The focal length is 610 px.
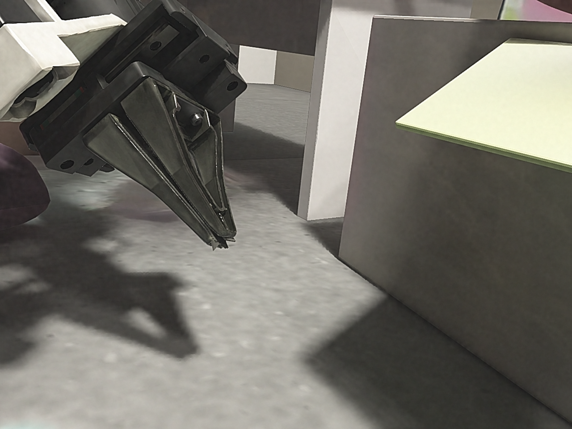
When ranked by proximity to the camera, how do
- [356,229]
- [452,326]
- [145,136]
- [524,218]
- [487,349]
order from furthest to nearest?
[356,229] → [452,326] → [487,349] → [524,218] → [145,136]

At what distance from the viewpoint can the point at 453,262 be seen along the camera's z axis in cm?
37.5

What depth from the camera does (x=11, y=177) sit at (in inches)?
17.74

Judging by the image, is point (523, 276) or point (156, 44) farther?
point (523, 276)

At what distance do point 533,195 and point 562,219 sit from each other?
0.02m

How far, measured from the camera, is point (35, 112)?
295mm

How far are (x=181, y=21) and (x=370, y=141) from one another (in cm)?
20.8

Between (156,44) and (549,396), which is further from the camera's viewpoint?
(549,396)

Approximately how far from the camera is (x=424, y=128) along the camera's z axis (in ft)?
0.77

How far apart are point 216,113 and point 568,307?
0.20 metres

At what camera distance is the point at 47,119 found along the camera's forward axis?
29.2 centimetres

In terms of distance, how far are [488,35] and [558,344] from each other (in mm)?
172

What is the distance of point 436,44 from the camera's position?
38.5 cm

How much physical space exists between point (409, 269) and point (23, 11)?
0.28 metres

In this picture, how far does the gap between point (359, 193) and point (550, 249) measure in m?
0.18

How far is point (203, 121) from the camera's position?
313 millimetres

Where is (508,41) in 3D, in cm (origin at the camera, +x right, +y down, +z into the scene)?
(11.8, -9.1, 32.4)

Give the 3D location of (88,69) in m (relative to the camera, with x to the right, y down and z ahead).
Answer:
(-0.092, -0.067, 0.286)

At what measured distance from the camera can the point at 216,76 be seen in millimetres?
312

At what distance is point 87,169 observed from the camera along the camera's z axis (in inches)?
12.78

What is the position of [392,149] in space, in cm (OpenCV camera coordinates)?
(7.4, -4.6, 42.9)

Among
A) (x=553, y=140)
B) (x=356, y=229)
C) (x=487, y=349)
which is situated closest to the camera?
(x=553, y=140)

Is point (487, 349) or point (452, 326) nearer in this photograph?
point (487, 349)
